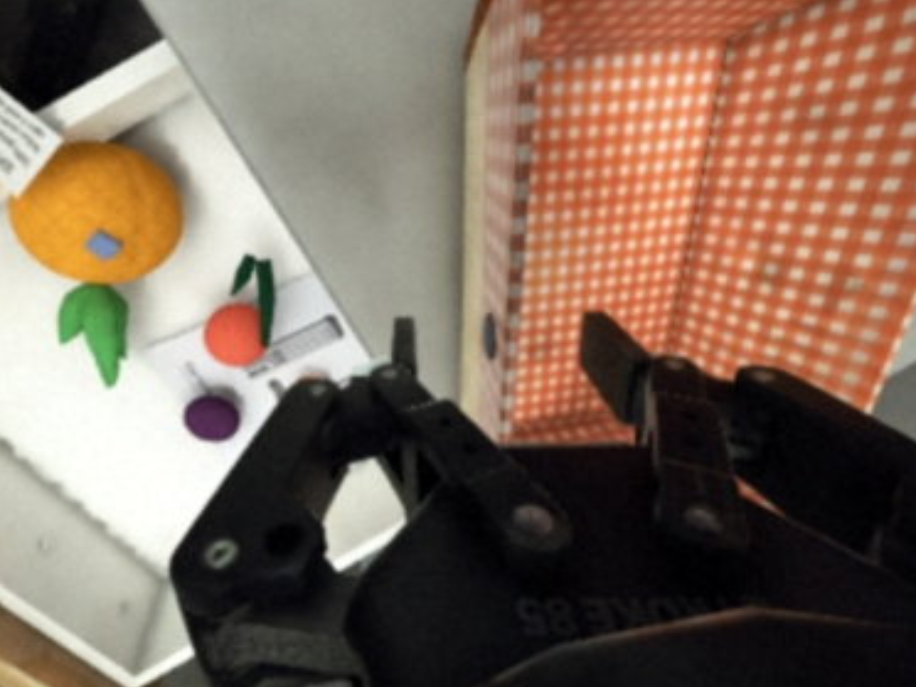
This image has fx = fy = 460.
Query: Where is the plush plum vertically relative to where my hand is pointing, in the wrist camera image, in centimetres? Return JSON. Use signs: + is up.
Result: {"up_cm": -16.6}
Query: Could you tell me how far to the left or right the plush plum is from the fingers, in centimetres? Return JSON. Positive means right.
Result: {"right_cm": -19.2}
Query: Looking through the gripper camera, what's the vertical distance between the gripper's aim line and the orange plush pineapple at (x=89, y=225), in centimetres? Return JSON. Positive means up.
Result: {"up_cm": 1.4}
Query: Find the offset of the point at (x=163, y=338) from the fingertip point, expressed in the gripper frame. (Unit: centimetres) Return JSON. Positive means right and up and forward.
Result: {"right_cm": -23.5, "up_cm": -10.2, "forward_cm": 19.7}
